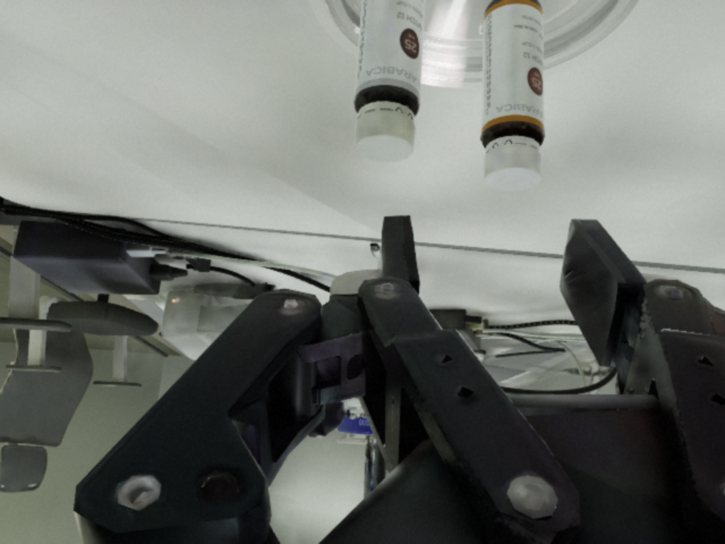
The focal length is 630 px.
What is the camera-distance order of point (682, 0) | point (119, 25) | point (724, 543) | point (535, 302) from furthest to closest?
point (535, 302) > point (119, 25) > point (682, 0) > point (724, 543)

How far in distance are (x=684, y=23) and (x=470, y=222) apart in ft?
0.836

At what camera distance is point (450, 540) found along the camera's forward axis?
7.5cm

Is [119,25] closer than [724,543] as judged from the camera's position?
No

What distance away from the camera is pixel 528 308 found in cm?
77.3

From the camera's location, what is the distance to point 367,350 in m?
0.122

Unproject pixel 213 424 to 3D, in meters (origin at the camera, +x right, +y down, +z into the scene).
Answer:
(-0.021, 0.022, 0.090)

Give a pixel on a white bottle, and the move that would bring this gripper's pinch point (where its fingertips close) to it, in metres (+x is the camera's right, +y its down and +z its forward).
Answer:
[399, 69], offset (-0.019, -0.065, 0.051)

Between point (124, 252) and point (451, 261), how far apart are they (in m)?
0.307

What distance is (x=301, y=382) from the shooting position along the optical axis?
0.396 ft

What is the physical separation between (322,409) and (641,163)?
33.5 cm

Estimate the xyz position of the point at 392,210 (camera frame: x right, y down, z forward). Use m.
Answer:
(0.024, -0.048, 0.496)

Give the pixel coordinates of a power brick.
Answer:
(91, 269)

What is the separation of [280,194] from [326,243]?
0.113 metres

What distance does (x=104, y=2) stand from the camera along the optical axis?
28.3 cm

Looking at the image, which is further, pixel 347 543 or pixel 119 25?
pixel 119 25

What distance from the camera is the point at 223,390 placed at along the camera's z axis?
97 millimetres

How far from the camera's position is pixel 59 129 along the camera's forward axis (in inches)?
15.91

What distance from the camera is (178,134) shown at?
399mm
